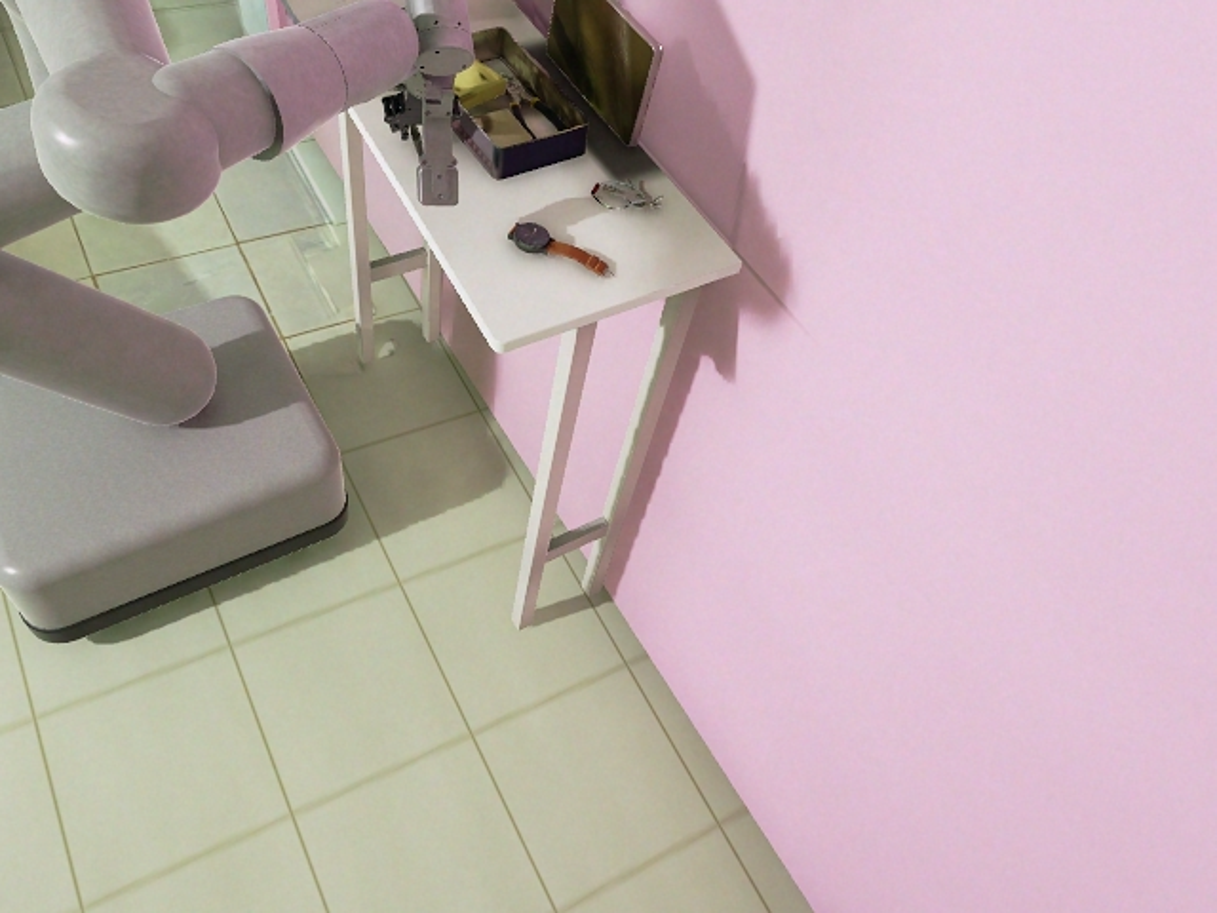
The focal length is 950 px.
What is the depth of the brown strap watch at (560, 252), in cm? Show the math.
True span ~ 12.2 cm
Endpoints: (511, 228), (604, 274)
Span in the image = sqrt((604 - 511)**2 + (274 - 228)**2) = 104 px
Distance = focal length * true span / span in the image = 950 * 12.2 / 104 = 111.4 cm
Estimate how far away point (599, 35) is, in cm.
121.6
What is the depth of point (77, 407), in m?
1.653
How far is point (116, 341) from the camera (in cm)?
144.0
